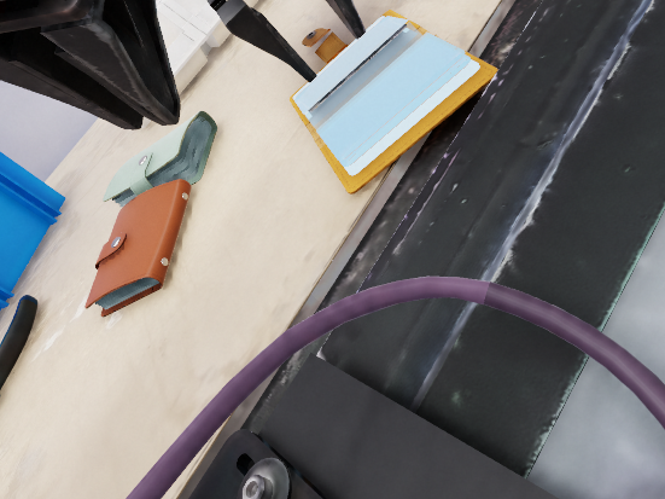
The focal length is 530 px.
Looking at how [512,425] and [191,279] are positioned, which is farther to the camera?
[191,279]

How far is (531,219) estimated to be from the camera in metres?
0.21

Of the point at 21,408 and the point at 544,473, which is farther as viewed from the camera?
the point at 21,408

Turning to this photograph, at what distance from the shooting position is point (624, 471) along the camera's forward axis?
144 millimetres

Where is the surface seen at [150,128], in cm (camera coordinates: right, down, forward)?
(-21.9, -14.5, 63.0)

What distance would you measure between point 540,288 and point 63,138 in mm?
837

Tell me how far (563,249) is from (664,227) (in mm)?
32

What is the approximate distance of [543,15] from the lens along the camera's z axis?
286 mm

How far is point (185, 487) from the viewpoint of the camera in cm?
25.2

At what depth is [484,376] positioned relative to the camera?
0.18 metres

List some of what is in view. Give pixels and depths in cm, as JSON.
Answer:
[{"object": "yellow card holder", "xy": [415, 106], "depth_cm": 30.3}, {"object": "brown card holder", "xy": [151, 220], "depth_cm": 41.7}, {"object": "blue handled pliers", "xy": [25, 312], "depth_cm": 48.4}]

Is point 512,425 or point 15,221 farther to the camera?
point 15,221

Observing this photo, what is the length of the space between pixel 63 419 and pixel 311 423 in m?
0.24

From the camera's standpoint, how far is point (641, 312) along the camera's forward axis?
0.17m

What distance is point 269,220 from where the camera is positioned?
344mm

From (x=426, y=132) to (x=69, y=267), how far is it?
39.8 centimetres

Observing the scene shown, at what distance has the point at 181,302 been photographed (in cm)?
35.1

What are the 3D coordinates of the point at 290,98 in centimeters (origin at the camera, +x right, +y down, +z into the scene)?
(-3.4, -12.2, 42.7)
